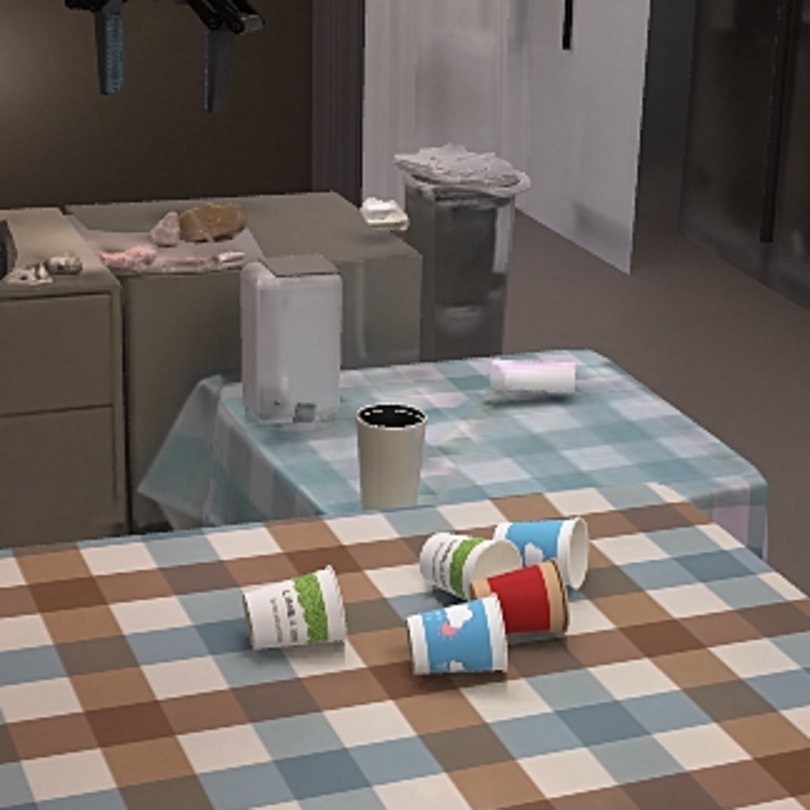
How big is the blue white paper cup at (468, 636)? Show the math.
Actual span ≈ 8.4 cm
Opposite edges: (410, 645), (504, 631)
Span in pixels = √((504 - 410)² + (645 - 631)²) = 95 px
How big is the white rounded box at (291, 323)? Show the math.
Actual span ≈ 21.2 cm
Opposite edges: (291, 255), (291, 419)
Span in pixels = 419 - 255 = 164 px
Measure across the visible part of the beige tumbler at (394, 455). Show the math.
Actual span ≈ 7.3 cm
Opposite edges: (357, 458), (422, 454)
Span in pixels = √((422 - 357)² + (458 - 454)²) = 65 px
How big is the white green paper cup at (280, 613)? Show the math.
Actual span ≈ 8.8 cm
Opposite edges: (245, 621), (341, 602)
Span in pixels = √((341 - 245)² + (621 - 602)²) = 98 px
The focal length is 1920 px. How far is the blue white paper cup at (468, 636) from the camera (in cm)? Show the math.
Distance = focal length × actual span / span in pixels = 1920 × 8.4 / 95 = 169.8 cm
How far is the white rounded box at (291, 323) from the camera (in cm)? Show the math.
Distance = focal length × actual span / span in pixels = 1920 × 21.2 / 164 = 248.2 cm
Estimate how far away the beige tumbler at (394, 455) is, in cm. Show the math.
Distance = focal length × actual span / span in pixels = 1920 × 7.3 / 65 = 215.6 cm
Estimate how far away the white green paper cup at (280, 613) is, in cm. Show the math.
Distance = focal length × actual span / span in pixels = 1920 × 8.8 / 98 = 172.4 cm
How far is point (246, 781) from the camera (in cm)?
154.0
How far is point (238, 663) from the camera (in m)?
1.72
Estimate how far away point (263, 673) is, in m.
1.71
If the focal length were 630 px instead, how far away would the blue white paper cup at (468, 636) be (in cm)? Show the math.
Distance = focal length × actual span / span in pixels = 630 × 8.4 / 95 = 55.7 cm
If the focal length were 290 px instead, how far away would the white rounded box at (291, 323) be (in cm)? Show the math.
Distance = focal length × actual span / span in pixels = 290 × 21.2 / 164 = 37.5 cm
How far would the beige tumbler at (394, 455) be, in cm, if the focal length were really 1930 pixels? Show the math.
Distance = focal length × actual span / span in pixels = 1930 × 7.3 / 65 = 216.8 cm
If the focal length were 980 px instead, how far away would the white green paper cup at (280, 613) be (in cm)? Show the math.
Distance = focal length × actual span / span in pixels = 980 × 8.8 / 98 = 88.0 cm
